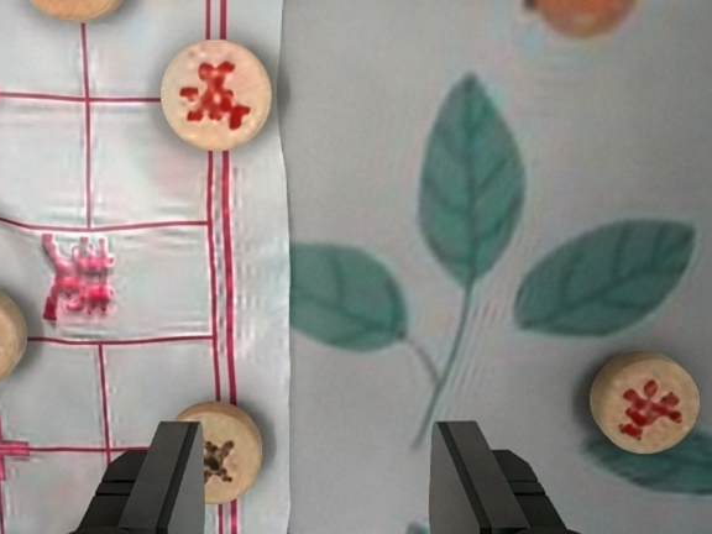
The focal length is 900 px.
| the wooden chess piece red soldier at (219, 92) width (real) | 2.5 centimeters |
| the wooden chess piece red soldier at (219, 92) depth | 20.0 centimeters |
